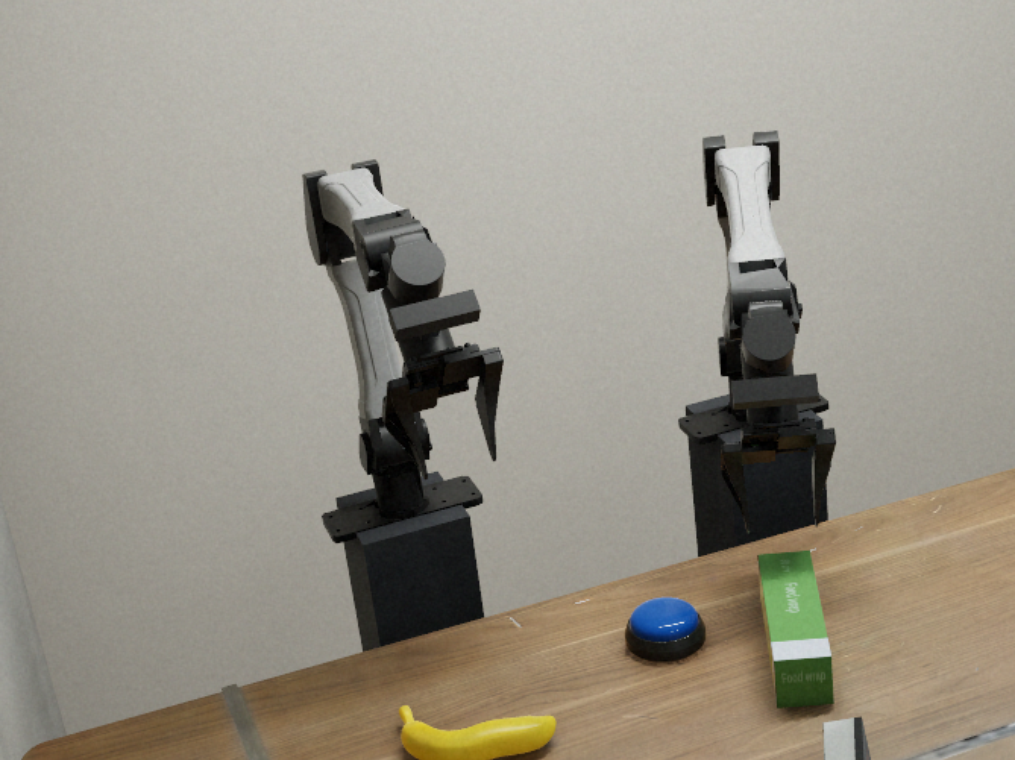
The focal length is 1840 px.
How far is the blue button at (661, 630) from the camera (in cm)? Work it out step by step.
Real size ≈ 8.7 cm
Endpoints: (625, 630), (705, 630)
Size in the image = 705 - 625 = 80 px
Distance from the camera = focal length × real size / size in the image = 1840 × 8.7 / 80 = 200.1 cm
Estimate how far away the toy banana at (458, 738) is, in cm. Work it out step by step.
Real size ≈ 14.7 cm
Endpoints: (400, 734), (544, 744)
Size in the image = √((544 - 400)² + (744 - 734)²) = 144 px
Distance from the camera = focal length × real size / size in the image = 1840 × 14.7 / 144 = 187.8 cm
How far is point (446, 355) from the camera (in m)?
1.918
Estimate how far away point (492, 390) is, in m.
1.948
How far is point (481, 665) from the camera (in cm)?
200.4
